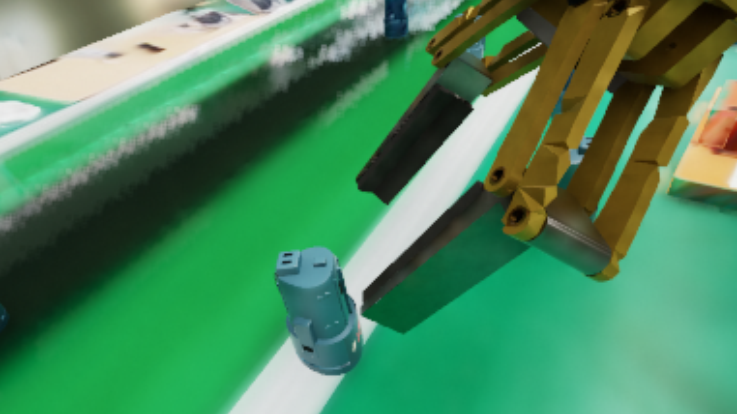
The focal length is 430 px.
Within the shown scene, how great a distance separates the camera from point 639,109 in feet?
0.476

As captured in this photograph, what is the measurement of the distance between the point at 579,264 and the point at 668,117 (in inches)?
1.89

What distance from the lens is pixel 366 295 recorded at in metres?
0.180

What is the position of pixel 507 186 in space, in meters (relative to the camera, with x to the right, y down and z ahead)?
(0.037, -0.005, 0.131)

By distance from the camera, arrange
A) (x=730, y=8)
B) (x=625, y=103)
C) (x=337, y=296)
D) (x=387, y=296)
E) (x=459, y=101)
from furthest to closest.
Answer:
(x=337, y=296), (x=459, y=101), (x=387, y=296), (x=625, y=103), (x=730, y=8)

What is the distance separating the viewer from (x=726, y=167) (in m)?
0.388

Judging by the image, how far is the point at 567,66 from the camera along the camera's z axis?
5.29 inches

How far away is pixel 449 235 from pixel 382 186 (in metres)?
0.100

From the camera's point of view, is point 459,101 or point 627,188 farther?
point 459,101

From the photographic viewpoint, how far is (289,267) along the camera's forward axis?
0.767ft

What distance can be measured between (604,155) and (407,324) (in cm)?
8.8

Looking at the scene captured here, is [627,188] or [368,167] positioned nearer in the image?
[627,188]

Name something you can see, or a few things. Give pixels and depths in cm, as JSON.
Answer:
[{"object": "blue cylinder", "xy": [310, 295], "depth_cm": 22.9}]

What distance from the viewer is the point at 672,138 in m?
0.131

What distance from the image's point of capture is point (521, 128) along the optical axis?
0.444ft

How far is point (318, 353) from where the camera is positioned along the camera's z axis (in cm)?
25.1

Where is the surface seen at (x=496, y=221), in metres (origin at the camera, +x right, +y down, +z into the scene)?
(0.037, 0.005, 0.142)

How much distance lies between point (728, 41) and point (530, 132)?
0.047 metres
